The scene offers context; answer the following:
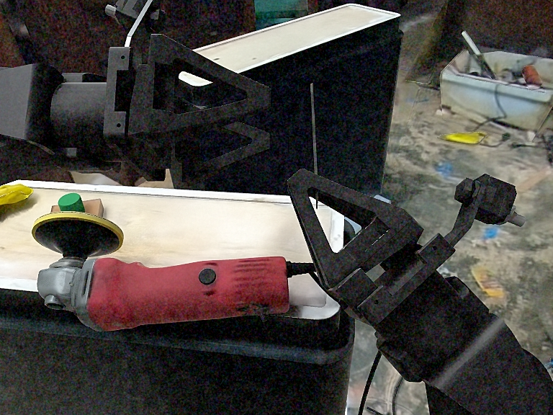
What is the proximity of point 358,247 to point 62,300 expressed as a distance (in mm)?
314

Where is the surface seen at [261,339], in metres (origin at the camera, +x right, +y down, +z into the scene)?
(-0.018, 0.150, 0.471)

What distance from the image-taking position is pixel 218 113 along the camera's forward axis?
258 mm

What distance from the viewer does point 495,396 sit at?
0.231m

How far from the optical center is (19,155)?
0.291 meters

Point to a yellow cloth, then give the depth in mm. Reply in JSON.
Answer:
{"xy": [15, 192], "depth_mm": 603}

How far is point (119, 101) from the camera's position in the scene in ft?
0.865

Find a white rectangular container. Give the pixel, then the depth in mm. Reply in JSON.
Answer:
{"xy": [522, 92], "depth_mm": 1883}

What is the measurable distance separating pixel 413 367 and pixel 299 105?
0.951 metres

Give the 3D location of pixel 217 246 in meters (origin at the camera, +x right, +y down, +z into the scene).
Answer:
(-0.075, 0.050, 0.534)

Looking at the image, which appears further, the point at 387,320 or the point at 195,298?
the point at 195,298

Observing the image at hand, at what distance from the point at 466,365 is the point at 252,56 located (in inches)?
37.69

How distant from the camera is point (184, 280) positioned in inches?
16.29

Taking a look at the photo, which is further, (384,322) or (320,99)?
(320,99)

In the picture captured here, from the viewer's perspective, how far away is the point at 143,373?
530 millimetres

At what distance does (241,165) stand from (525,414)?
909mm

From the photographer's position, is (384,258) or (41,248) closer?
(384,258)

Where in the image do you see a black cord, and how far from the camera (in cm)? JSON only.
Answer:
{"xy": [362, 403], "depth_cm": 61.6}

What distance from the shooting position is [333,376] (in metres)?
0.475

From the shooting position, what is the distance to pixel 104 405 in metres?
0.611
